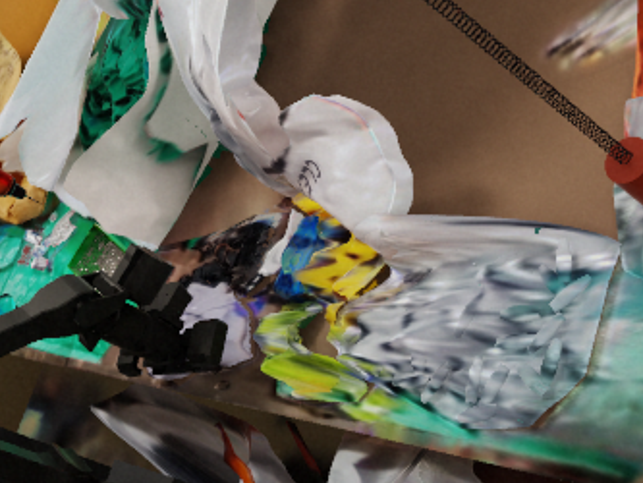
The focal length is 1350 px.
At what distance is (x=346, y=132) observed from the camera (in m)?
1.681

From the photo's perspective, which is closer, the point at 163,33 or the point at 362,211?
the point at 362,211

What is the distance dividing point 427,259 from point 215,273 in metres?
0.406

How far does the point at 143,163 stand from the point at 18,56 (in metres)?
0.425

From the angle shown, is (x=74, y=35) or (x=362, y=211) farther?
(x=74, y=35)

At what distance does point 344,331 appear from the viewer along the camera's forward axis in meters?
1.741

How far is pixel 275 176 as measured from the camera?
185.1cm

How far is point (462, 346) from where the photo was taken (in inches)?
63.36

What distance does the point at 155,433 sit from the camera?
7.494 feet

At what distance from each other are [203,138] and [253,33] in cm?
32.1

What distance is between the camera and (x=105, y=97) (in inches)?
88.28

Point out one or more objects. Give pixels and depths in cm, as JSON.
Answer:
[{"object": "white sack", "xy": [342, 161], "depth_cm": 169.7}, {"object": "white plastic bag", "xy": [143, 153], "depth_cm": 197.6}]

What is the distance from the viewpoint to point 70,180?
1.939 meters

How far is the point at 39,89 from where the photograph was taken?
200.5 cm

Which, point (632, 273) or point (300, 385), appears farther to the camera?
point (300, 385)

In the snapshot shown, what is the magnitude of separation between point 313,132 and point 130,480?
0.581 metres

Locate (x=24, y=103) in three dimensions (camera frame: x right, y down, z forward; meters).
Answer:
(-0.443, -0.206, 2.017)

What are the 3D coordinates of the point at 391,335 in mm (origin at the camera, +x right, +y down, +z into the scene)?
(86, 116, 1678)
